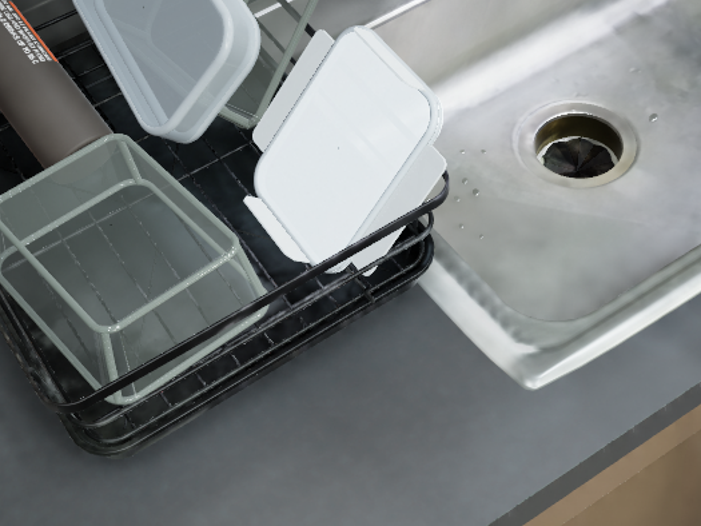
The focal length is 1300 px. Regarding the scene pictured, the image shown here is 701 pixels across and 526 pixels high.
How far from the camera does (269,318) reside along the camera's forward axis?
3.032ft

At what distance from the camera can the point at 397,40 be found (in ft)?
3.937

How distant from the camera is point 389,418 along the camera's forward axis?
0.914 metres

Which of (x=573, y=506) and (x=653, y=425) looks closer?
(x=653, y=425)

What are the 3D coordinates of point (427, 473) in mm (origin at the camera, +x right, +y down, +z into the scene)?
(53, 143, 884)

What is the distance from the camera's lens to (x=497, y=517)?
33.82 inches

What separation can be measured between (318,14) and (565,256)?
1.030ft

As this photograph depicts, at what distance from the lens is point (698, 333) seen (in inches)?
36.83

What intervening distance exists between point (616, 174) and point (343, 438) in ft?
1.484

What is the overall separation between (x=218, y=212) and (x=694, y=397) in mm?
377

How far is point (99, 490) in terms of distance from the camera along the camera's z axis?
0.899 meters

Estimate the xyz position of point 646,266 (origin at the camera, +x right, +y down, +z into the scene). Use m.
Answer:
(0.262, 0.003, 1.142)

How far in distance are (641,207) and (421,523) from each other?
17.80 inches

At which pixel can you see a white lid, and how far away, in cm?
(330, 188), 94.0 cm

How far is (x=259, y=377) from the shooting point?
921mm

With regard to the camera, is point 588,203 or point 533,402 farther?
point 588,203

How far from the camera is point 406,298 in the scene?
0.978 m

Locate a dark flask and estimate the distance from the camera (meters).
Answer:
(63, 124), 0.957 meters

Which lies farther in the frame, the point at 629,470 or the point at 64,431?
the point at 629,470
